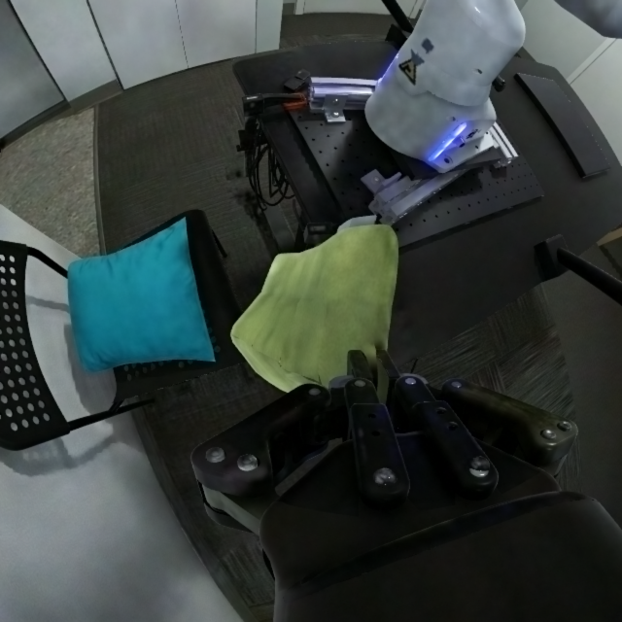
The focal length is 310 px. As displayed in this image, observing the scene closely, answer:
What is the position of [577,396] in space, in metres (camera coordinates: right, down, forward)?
(1.488, 0.474, 1.248)

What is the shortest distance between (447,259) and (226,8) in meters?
1.604

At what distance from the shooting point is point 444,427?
0.082m

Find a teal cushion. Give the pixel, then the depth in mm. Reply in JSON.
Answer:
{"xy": [156, 307], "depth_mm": 552}

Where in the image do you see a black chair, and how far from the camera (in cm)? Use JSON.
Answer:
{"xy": [204, 265], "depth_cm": 66.9}

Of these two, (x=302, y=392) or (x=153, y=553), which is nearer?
(x=302, y=392)

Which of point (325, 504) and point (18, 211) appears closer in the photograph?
point (325, 504)

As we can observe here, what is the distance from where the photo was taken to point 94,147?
111.5 cm

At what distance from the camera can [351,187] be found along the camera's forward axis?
0.410 m

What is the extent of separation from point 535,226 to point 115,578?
1.133 meters

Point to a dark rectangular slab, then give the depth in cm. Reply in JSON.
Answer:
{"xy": [542, 99], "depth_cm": 54.3}

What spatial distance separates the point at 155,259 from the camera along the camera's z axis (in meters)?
0.557

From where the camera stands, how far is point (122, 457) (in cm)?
72.0

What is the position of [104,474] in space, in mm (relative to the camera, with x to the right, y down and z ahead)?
(-520, 413, 590)

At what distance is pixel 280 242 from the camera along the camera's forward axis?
1.066 meters

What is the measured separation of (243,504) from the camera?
6.9 centimetres

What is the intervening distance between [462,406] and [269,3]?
5.987 ft

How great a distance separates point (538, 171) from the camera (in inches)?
19.95

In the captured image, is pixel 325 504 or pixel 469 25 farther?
pixel 469 25

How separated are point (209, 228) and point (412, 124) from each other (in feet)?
1.763
